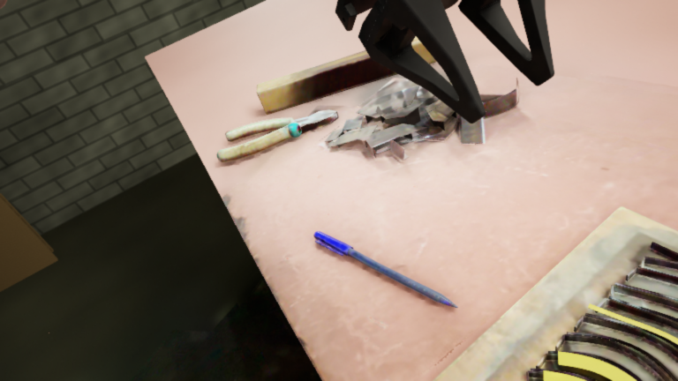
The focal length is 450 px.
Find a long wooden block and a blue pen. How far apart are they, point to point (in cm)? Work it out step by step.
Long wooden block: pixel (355, 67), depth ≈ 61.9 cm
Blue pen: pixel (355, 254), depth ≈ 39.9 cm
Difference across the image ≈ 22.8 cm
Depth difference = 61.9 - 39.9 = 22.0 cm
Straight-line distance = √(difference across the image² + depth difference²) = √(22.8² + 22.0²) = 31.7 cm
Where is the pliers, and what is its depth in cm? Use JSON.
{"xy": [292, 128], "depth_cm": 57.0}
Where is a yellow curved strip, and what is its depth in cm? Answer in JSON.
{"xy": [657, 331], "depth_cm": 27.1}
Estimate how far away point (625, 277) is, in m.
0.309
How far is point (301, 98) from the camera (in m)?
0.638
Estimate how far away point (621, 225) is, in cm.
34.0
